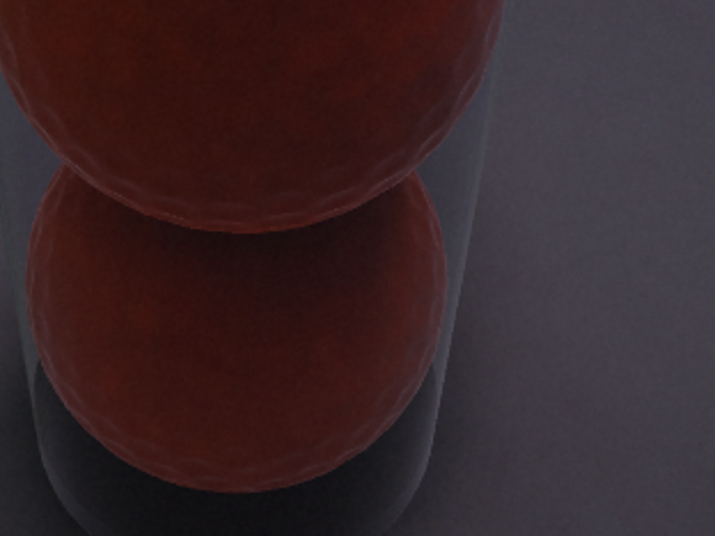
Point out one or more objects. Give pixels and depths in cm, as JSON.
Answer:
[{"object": "clear plastic tube", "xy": [202, 420], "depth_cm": 14.1}]

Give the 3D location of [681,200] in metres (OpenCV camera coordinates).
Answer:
(0.041, -0.009, 0.206)

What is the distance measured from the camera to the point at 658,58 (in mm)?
222

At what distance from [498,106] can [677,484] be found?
0.060 metres

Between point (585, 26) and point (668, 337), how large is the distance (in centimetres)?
5.5

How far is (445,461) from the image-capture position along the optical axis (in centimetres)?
17.8

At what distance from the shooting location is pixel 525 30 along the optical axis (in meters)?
0.224

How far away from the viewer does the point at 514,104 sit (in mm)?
215

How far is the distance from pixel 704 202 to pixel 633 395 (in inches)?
1.29

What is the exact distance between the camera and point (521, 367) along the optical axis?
0.614 feet

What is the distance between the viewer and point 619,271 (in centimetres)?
19.7

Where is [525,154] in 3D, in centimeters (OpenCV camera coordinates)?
(2.2, -1.5, 20.9)

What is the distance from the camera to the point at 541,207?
0.667 ft

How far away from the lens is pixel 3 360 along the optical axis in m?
0.183
